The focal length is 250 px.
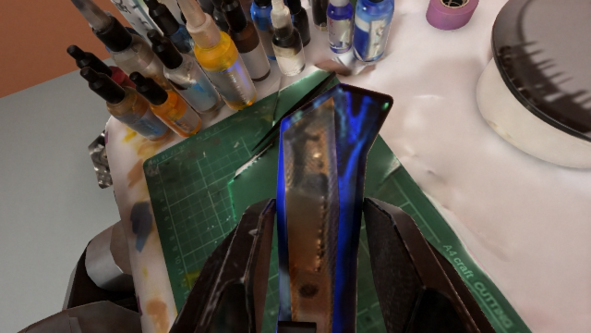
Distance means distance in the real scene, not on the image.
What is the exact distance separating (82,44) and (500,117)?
6.341 feet

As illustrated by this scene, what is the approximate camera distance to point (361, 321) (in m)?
0.18

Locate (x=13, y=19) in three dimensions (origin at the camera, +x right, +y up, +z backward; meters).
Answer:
(-1.377, 0.715, -1.226)

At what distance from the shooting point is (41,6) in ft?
3.96

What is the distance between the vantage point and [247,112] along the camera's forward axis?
10.35 inches

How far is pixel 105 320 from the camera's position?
236 mm

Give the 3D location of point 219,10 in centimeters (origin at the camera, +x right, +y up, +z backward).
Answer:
(-7.2, 14.8, -23.9)

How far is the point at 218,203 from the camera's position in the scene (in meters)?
0.23

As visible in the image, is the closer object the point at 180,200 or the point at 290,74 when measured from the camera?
the point at 180,200

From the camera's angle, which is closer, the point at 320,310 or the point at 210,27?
the point at 320,310

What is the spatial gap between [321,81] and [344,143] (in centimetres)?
17.1

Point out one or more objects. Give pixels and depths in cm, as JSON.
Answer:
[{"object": "tall blue paint bottle", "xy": [370, 28], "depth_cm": 22.4}, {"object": "tall yellow paint bottle", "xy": [215, 67], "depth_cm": 21.1}, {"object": "round white container", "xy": [567, 151], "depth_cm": 17.7}, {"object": "blue utility knife", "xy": [338, 124], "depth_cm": 9.5}]

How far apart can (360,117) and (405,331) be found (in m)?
0.07

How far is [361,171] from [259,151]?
0.527 feet

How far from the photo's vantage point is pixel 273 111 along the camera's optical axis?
258 mm

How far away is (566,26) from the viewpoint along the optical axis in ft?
0.59

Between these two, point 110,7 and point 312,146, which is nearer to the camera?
point 312,146

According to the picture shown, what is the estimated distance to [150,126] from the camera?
0.25 m
